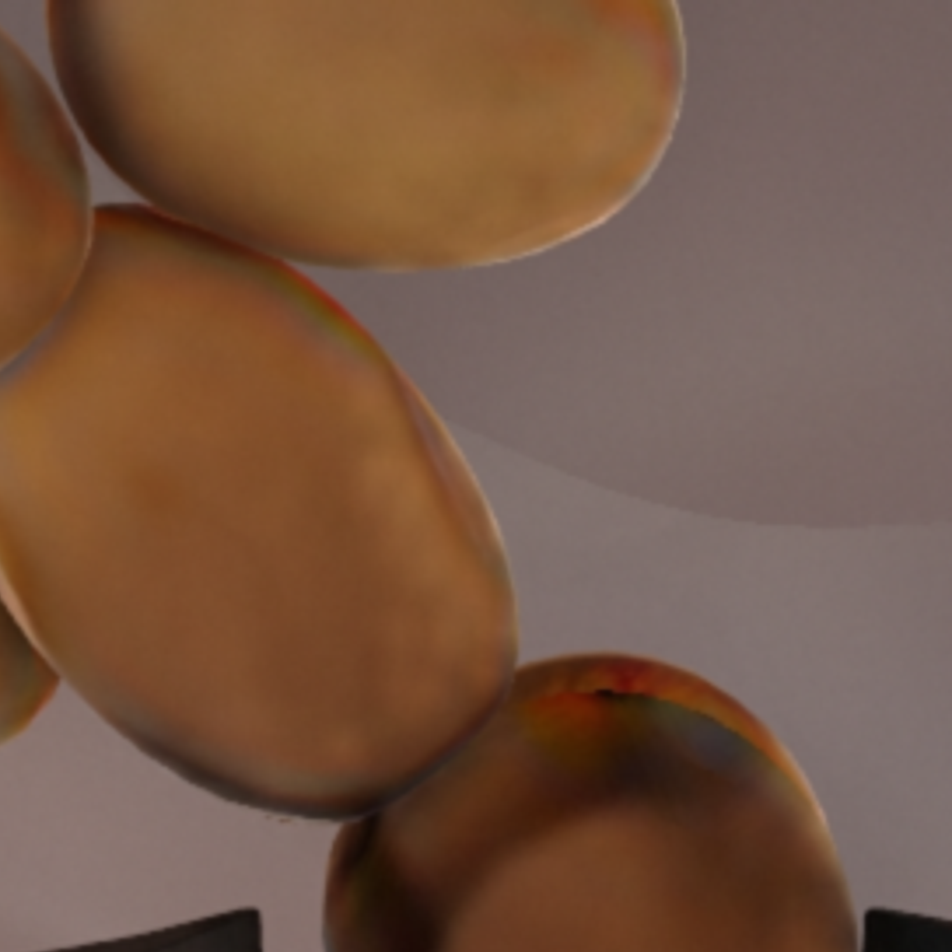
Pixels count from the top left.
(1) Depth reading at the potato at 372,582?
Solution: About 0.115m.
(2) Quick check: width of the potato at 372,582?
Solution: It measures about 0.066m.
